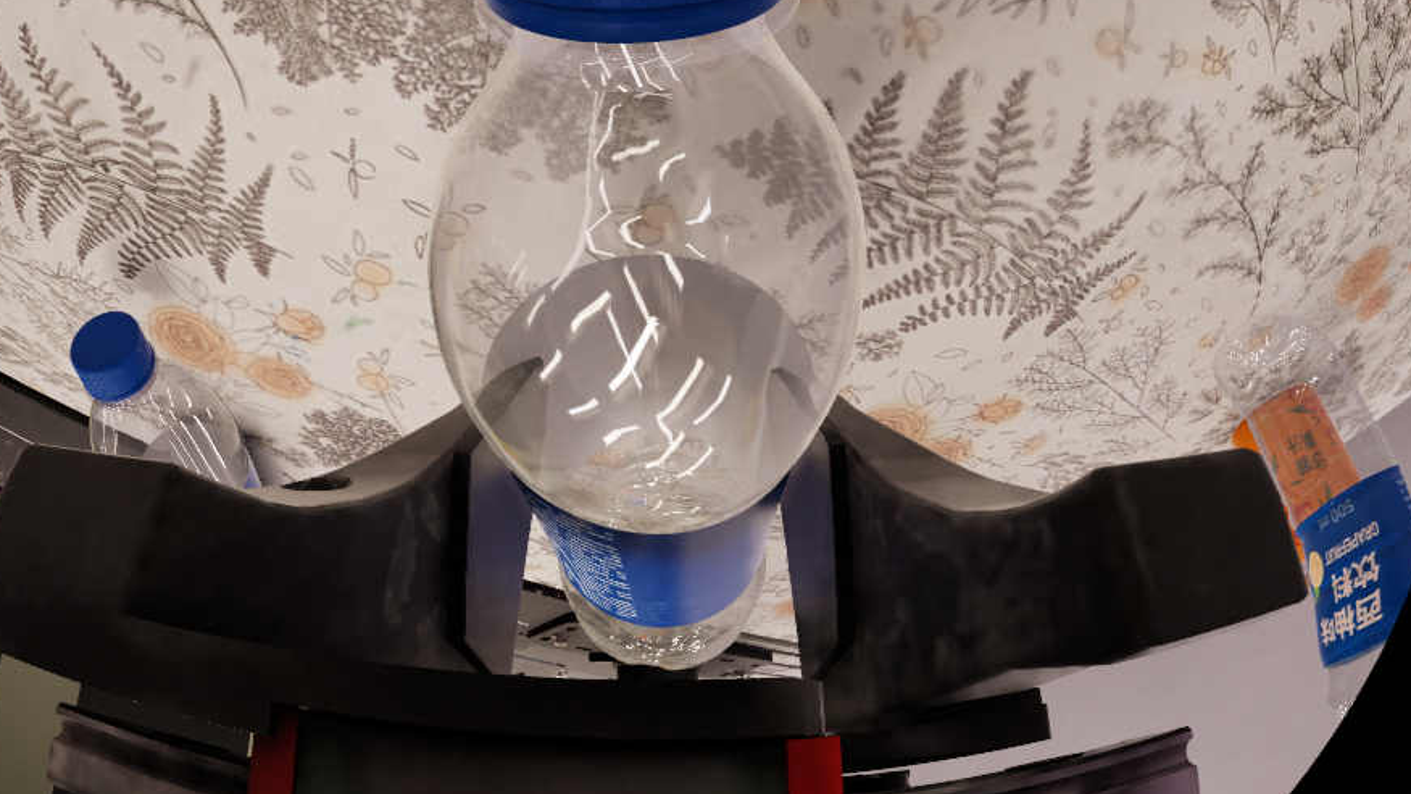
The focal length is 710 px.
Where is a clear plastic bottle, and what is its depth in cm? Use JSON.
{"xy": [586, 334], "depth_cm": 6.9}
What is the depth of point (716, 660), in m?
0.52
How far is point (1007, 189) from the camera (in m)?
0.19
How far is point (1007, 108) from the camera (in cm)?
17.1
